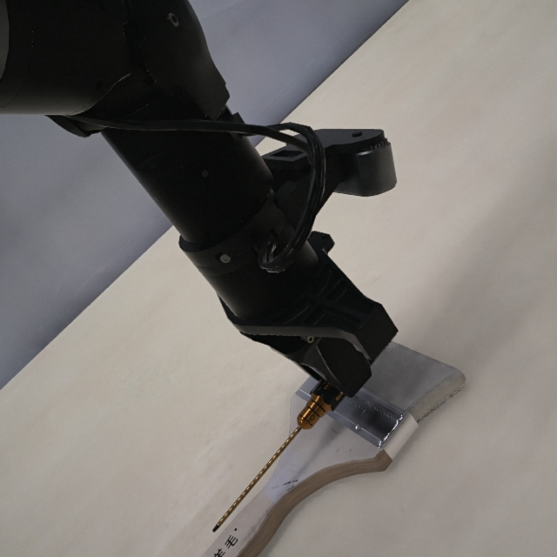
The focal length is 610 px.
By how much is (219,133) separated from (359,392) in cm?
20.1

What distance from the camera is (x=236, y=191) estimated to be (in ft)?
0.946

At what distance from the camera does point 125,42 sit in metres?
0.237

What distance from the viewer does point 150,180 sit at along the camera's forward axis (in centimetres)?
28.4

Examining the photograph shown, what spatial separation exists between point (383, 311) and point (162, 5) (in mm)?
164

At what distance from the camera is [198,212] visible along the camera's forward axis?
289mm

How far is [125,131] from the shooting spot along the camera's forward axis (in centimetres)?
27.1

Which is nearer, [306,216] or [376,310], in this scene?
[306,216]

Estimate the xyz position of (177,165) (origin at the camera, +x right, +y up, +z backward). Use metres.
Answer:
(-0.046, 0.051, -0.275)

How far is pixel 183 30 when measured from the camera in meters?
0.265

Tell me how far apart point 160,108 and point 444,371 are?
23.0cm

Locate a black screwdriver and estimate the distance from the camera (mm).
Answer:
(317, 402), 374 mm

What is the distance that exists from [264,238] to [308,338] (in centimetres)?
6.1

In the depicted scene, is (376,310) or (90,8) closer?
(90,8)

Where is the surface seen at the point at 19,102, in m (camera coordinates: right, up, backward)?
(-0.090, 0.061, -0.212)

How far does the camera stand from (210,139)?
276mm

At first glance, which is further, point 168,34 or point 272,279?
point 272,279

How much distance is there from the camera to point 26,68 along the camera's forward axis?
201 millimetres
